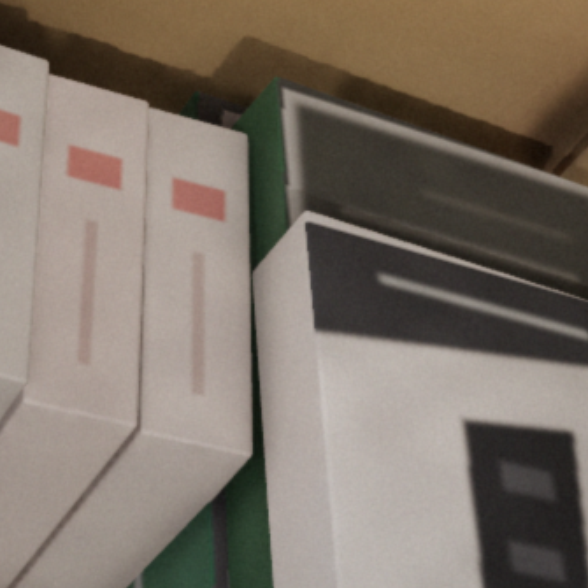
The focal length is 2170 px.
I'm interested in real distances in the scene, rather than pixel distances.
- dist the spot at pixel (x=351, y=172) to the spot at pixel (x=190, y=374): 5.5 centimetres
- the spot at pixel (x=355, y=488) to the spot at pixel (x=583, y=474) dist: 4.7 centimetres
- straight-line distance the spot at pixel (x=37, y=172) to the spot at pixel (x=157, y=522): 6.2 centimetres
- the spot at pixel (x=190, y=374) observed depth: 35.2 centimetres
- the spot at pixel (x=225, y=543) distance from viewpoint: 35.7 centimetres
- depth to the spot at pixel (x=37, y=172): 36.1 centimetres
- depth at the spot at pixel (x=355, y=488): 33.1 centimetres
